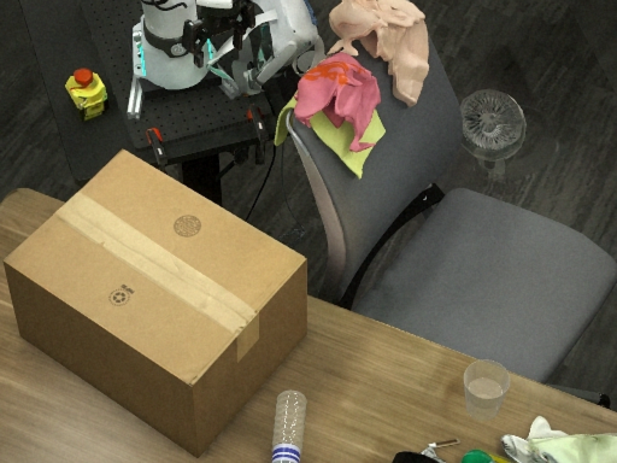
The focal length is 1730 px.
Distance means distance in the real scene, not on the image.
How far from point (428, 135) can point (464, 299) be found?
36.5cm

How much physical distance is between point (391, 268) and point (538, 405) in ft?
1.92

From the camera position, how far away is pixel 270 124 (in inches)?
146.34

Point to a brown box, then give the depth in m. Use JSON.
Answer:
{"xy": [158, 300], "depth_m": 3.215}

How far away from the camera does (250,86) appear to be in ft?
11.97

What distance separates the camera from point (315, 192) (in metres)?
3.49

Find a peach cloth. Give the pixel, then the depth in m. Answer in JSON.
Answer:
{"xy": [404, 21], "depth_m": 3.486}

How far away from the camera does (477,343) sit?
365.2 cm

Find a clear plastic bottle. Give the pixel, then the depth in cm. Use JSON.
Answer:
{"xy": [285, 453], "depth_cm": 324.9}

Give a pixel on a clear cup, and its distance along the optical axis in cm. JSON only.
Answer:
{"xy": [485, 394], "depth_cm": 333.2}

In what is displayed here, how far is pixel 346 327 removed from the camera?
3492mm

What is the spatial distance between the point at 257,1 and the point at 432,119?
449 mm

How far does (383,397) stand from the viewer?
339.2 cm

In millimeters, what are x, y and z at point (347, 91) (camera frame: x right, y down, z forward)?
(76, -272, 3338)

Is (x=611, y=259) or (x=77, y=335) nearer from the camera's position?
(x=77, y=335)

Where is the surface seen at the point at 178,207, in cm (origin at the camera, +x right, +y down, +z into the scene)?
(-25.1, -4.6, 334.8)

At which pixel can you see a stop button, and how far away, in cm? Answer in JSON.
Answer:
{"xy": [84, 87], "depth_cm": 368.7}

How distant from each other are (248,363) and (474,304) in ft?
2.15

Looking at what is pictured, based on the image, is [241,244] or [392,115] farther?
[392,115]

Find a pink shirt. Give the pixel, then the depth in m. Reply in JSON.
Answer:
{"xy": [325, 91], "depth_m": 3.340}

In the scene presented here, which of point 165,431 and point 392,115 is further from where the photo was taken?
point 392,115

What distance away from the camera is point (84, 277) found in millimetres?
3247

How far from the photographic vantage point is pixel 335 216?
3504 mm
